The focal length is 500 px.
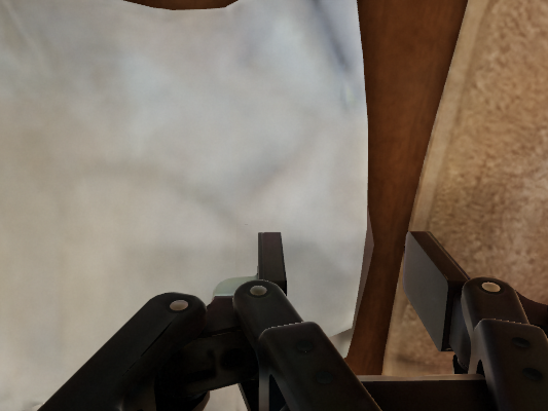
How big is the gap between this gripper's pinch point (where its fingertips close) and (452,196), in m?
0.051

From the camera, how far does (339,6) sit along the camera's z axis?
0.541 feet

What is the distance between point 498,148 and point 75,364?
0.180 meters

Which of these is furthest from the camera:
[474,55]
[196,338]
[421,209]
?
[421,209]

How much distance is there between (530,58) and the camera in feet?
0.553

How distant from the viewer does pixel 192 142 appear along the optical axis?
17.5 cm

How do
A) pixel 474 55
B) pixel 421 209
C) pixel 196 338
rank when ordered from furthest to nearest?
pixel 421 209 > pixel 474 55 > pixel 196 338

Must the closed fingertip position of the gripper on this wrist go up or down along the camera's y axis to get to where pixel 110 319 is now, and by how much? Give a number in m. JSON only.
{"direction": "down", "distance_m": 0.027}

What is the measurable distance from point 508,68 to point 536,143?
0.089ft

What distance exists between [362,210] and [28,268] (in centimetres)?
13.0

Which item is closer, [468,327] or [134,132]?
[468,327]

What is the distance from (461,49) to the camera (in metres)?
0.171

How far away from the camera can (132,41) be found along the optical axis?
159 millimetres

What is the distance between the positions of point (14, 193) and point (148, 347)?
0.389 ft

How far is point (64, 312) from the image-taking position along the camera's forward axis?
0.199 metres

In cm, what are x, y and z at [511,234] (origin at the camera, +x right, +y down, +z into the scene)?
(8.7, 1.1, 18.4)

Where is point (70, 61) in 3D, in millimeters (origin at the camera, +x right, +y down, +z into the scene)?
(-66, -47, 163)

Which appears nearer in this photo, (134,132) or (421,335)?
(134,132)

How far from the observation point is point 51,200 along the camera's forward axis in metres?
0.189

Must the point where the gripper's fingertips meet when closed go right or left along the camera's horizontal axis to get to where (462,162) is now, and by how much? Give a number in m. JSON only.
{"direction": "right", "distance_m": 0.045}

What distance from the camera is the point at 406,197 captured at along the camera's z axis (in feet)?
0.633

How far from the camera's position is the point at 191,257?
19.4cm

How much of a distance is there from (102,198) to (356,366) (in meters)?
0.128

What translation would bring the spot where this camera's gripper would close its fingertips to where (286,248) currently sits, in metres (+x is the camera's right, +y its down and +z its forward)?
(-0.018, -0.001, 0.020)

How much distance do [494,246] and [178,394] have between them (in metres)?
0.127

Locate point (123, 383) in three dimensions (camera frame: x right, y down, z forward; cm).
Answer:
(-2.6, 3.1, 8.8)
